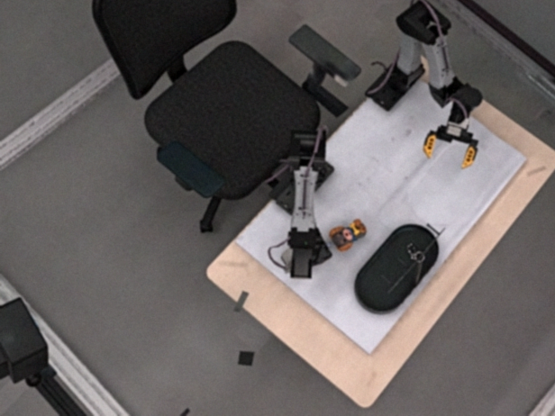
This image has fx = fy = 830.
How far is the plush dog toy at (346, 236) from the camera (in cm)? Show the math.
Physical size ≈ 10.3 cm
Edge pixels: (333, 242), (366, 228)
Size in pixels = sqrt((366 - 333)^2 + (242 - 228)^2) = 36 px
Depth = focal length * physical size / size in pixels = 830 * 10.3 / 36 = 237.5 cm
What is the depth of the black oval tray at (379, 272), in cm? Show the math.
Physical size ≈ 15.5 cm
Edge pixels: (379, 247), (420, 282)
Size in pixels = sqrt((420 - 379)^2 + (282 - 247)^2) = 54 px
Depth = focal length * physical size / size in pixels = 830 * 15.5 / 54 = 238.2 cm
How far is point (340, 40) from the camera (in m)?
3.468
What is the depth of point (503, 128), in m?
2.643
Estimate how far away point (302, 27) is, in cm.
269.5
